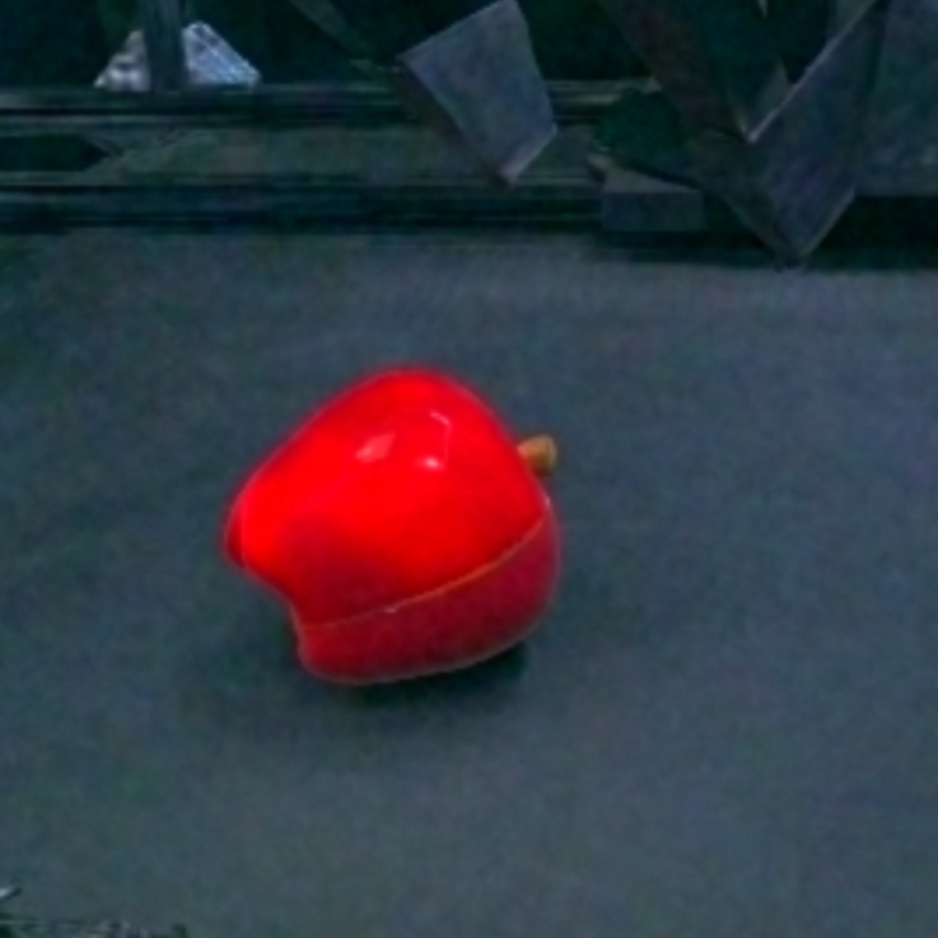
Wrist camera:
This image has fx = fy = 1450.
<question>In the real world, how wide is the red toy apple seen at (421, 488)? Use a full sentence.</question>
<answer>The real-world width of the red toy apple seen at (421, 488) is close to 50 millimetres.</answer>
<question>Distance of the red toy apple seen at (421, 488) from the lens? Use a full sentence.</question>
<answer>The red toy apple seen at (421, 488) appears at a camera distance of 246 millimetres.</answer>
